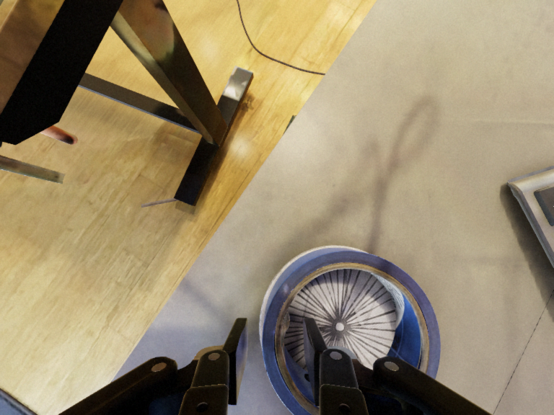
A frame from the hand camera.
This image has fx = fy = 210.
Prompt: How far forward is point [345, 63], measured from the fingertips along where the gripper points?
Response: 17 millimetres

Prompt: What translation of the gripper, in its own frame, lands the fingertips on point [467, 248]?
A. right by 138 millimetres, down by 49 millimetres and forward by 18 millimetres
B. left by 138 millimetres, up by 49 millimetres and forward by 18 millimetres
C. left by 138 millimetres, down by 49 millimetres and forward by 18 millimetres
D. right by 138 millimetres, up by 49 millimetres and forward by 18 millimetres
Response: D. right by 138 millimetres, up by 49 millimetres and forward by 18 millimetres

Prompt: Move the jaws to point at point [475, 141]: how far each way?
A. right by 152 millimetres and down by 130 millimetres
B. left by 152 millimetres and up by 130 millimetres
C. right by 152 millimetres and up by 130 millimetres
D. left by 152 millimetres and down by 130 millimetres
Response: C. right by 152 millimetres and up by 130 millimetres

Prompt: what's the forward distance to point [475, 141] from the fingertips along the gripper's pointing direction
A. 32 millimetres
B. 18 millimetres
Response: B. 18 millimetres

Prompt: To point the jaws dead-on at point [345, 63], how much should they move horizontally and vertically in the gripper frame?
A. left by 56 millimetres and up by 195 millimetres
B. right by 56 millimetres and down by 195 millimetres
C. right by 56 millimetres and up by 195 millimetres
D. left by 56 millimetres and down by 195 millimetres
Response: C. right by 56 millimetres and up by 195 millimetres

